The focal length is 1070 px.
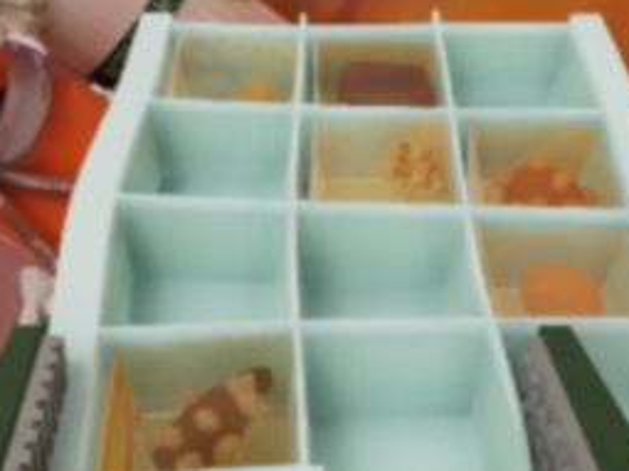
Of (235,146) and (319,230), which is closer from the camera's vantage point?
(319,230)

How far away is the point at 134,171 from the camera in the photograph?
0.691ft

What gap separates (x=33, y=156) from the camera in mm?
375

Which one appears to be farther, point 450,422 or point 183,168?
point 183,168

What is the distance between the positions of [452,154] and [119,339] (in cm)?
8.2

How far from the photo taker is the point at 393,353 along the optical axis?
17.6cm

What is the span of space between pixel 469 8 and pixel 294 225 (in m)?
0.19

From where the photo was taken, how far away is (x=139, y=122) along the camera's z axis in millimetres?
216

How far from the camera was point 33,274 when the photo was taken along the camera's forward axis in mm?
494

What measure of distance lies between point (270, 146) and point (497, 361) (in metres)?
0.08

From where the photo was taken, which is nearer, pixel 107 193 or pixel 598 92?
pixel 107 193

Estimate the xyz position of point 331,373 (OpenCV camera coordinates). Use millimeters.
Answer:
(3, 23, 177)

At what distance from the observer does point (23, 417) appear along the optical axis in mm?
139

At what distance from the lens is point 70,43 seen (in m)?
0.40

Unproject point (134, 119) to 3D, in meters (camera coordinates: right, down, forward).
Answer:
(-0.037, -0.024, 0.216)

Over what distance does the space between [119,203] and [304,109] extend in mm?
49

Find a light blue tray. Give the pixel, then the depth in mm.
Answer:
[420,341], 175 mm

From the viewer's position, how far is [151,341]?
0.17m
